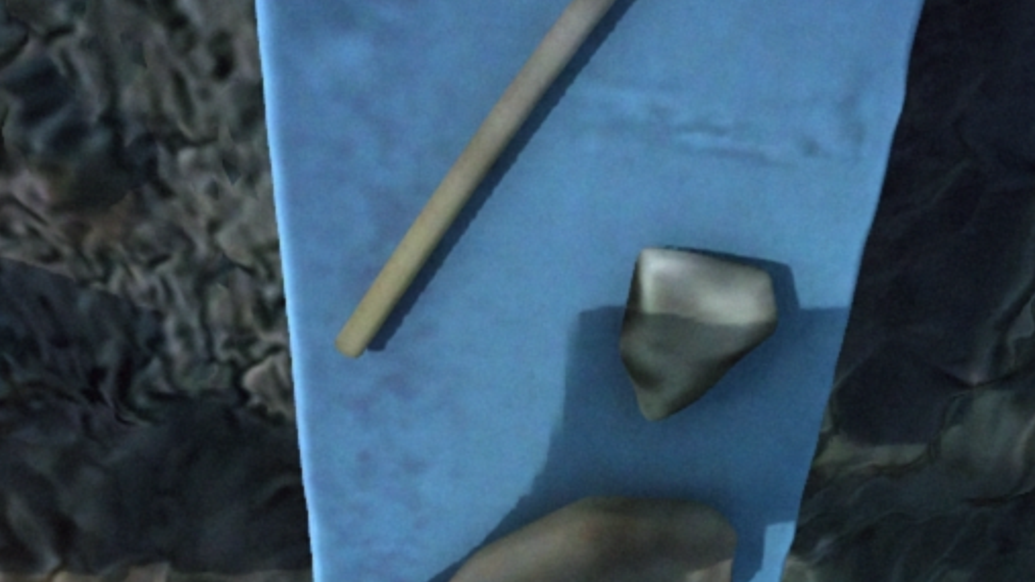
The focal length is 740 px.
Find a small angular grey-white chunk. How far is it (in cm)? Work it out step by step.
Location: (672, 364)
Edge pixels: (623, 327), (753, 351)
Size in pixels = sqrt((753 - 623)^2 + (351 - 327)^2) = 132 px
Real size: about 2.3 cm
Distance = focal length * real size / size in pixels = 740 * 2.3 / 132 = 12.9 cm
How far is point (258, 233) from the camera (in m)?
0.30
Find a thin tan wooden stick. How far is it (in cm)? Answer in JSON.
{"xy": [552, 60], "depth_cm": 10.3}
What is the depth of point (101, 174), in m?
0.28
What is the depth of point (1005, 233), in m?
0.35
